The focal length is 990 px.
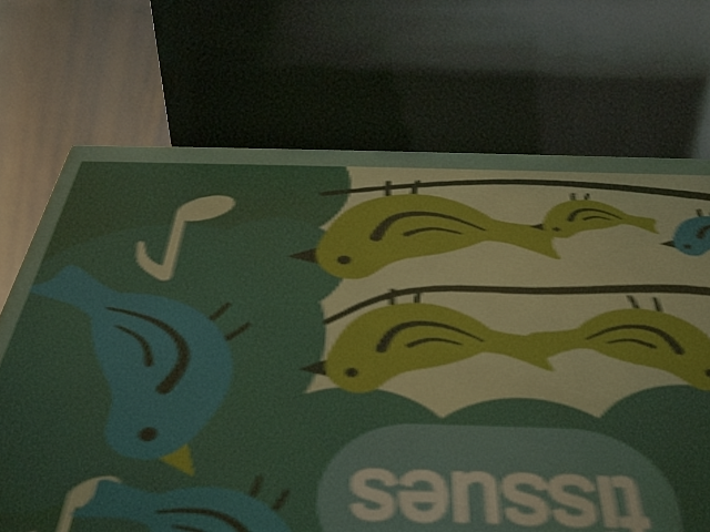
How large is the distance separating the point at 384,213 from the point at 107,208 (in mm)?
41

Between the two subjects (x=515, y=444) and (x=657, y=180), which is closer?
(x=515, y=444)

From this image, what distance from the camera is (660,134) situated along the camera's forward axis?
181 mm

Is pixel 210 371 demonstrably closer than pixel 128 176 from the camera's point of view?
Yes

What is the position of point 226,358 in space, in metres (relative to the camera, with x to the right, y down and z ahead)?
(-0.016, 0.012, 0.123)

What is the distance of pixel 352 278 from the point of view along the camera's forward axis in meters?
0.134

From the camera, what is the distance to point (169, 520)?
106 millimetres

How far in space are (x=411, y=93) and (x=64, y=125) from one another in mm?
137

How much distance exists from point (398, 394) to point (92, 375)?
0.123ft

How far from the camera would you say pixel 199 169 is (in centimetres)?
15.3

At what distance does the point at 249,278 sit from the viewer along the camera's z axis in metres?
0.134

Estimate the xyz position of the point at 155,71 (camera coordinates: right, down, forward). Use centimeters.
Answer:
(-5.4, -5.3, 26.9)

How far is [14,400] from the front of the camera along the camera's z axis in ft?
0.388

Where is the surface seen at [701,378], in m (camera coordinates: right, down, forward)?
(0.043, 0.014, 0.122)

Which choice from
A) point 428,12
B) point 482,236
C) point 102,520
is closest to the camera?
point 102,520

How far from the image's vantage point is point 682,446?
0.114m

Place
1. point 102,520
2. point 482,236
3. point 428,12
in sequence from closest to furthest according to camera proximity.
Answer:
point 102,520, point 482,236, point 428,12

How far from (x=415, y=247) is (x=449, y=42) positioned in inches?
2.00

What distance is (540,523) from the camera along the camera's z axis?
0.106 meters

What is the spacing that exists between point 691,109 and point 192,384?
0.353 feet

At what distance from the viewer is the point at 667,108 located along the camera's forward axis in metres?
0.178

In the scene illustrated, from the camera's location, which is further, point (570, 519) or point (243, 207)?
point (243, 207)
